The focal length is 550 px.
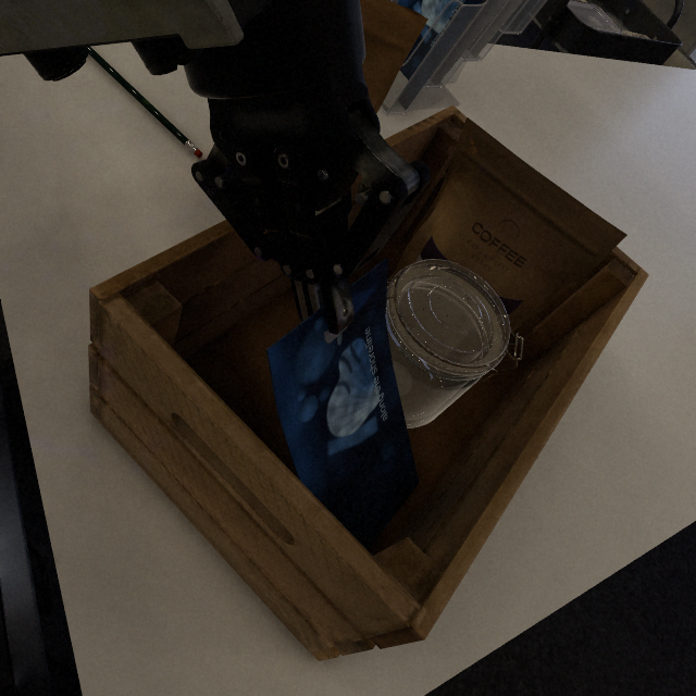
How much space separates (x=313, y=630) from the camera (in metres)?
0.311

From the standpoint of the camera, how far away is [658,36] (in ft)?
4.698

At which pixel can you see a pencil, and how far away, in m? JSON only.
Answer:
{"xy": [146, 104], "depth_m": 0.535}

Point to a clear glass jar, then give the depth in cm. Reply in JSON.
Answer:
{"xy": [434, 344], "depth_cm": 35.8}

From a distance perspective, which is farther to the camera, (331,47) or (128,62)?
(128,62)

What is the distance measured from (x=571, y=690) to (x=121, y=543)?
1.176 meters

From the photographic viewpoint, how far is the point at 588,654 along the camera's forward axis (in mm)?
1204

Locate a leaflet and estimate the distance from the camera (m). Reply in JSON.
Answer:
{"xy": [326, 402], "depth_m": 0.312}

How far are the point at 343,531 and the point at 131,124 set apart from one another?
45.4 cm

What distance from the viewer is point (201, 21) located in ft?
0.392

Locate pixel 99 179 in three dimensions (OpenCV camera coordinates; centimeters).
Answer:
(-21.5, -14.5, 47.4)

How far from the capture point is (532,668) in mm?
1142

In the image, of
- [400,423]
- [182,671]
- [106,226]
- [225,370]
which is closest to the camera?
[182,671]

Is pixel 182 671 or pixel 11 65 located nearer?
pixel 182 671

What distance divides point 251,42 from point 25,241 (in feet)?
1.026

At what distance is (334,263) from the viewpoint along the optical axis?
0.831 ft

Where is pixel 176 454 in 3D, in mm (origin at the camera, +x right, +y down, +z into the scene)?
(-94, 58, 300)

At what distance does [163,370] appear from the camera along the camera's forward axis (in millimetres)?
253

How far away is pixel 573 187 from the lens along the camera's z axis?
2.495ft

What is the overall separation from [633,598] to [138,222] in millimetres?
1407
